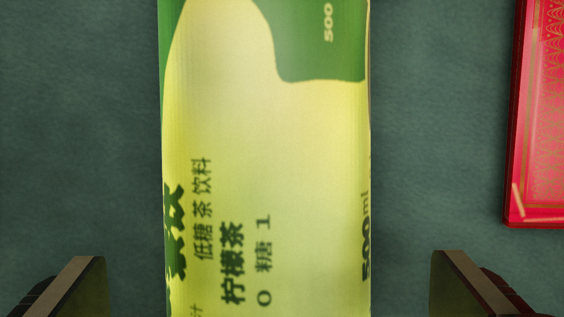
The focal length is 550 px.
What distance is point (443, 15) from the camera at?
~18.8 cm.
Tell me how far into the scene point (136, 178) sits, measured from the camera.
~18.9 cm.
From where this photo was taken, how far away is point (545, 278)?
~19.8 cm.
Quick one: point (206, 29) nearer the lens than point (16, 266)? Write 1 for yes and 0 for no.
1
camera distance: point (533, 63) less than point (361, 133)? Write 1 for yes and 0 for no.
0
